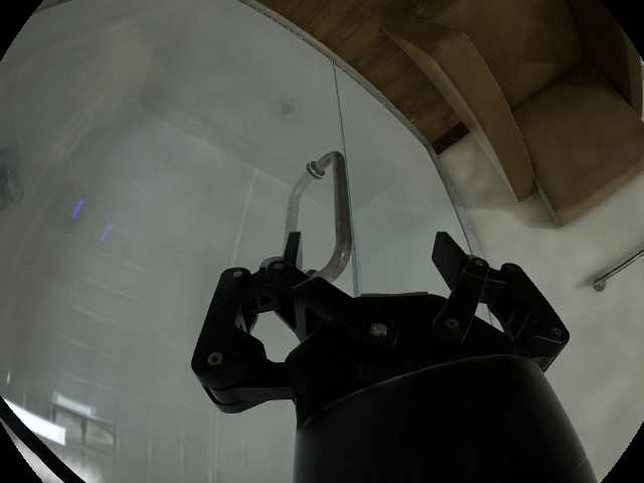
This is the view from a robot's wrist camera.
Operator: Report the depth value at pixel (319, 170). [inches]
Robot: 15.6 in, roughly.
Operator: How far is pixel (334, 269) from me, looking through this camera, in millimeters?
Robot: 261 mm from the camera.
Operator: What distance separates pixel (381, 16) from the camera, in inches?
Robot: The camera is 31.7 in from pixel (381, 16).
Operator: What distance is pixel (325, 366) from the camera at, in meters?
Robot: About 0.068 m from the camera.
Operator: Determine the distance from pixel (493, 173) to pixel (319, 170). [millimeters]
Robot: Approximately 1018 mm.
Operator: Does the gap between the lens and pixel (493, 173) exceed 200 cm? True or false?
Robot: False
